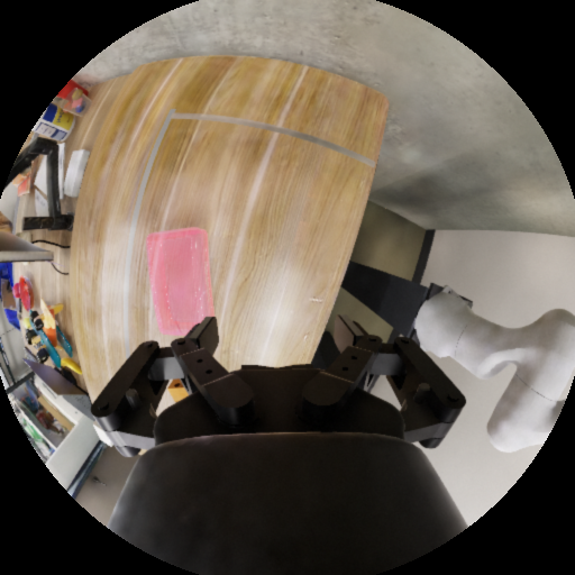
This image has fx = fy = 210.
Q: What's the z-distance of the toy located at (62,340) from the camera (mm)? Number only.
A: 432
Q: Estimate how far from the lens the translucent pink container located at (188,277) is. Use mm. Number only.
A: 338
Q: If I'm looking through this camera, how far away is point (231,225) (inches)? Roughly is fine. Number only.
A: 15
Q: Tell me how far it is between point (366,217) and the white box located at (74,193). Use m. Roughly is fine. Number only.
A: 1.47
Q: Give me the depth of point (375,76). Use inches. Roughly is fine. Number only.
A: 10
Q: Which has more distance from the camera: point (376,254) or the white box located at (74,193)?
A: point (376,254)
